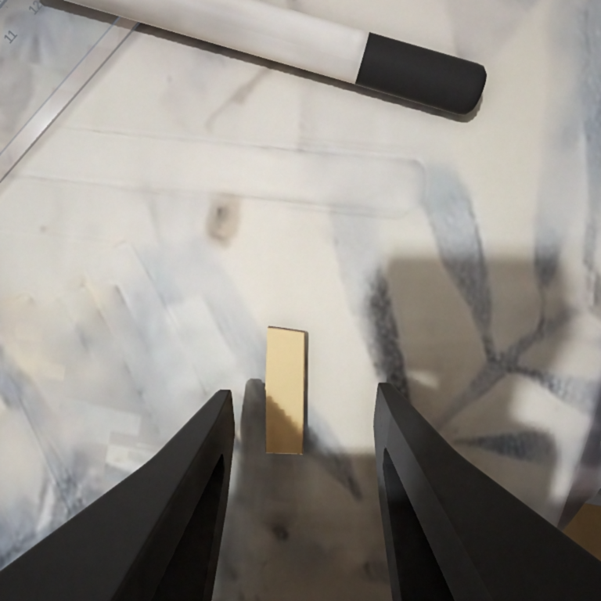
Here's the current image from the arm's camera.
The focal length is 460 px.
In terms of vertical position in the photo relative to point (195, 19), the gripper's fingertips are further down.
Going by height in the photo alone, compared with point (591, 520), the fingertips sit higher.
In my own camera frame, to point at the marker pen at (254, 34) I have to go up.
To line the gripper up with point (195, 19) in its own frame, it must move 0.080 m up.
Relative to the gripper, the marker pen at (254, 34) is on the left.
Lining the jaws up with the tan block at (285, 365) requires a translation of 0.005 m to the left and 0.002 m up.
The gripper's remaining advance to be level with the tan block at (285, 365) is 0.013 m.
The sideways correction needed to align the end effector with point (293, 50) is 0.003 m to the left.
